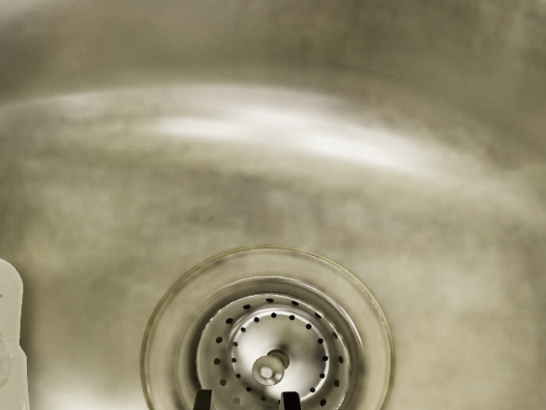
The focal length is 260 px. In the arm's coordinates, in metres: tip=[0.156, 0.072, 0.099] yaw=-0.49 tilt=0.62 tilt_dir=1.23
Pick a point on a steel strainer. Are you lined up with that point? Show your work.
Steel strainer: at (271, 343)
Spot straight below the gripper: (255, 379)
Error right in the image ≈ 0.009 m
Error up in the image ≈ 0.023 m
Image right, in the arm's axes = (cos(yaw), sin(yaw)) = (cos(-0.49), sin(-0.49)) = (0.882, -0.471)
Image up, in the arm's axes = (-sin(yaw), cos(yaw)) = (0.471, 0.882)
Move = error right × image right + error up × image up = 0.009 × (0.882, -0.471) + 0.023 × (0.471, 0.882) = (0.019, 0.016) m
Target = tip + move = (0.156, 0.072) + (0.019, 0.016) = (0.175, 0.088) m
Distance to move = √(0.019² + 0.016²) = 0.025 m
Lined up (within 0.02 m)? 0.025 ≥ 0.02, so no
